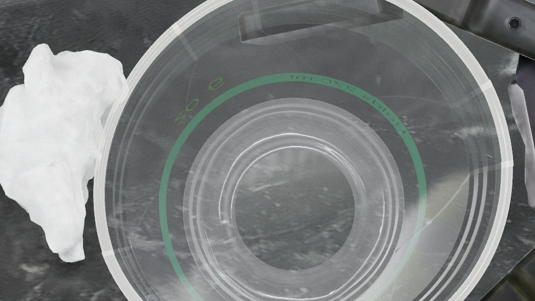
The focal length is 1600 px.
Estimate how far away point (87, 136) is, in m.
0.609
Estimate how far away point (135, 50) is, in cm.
77.0
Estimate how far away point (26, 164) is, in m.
0.594
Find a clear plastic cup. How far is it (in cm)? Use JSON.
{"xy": [313, 204], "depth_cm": 43.9}
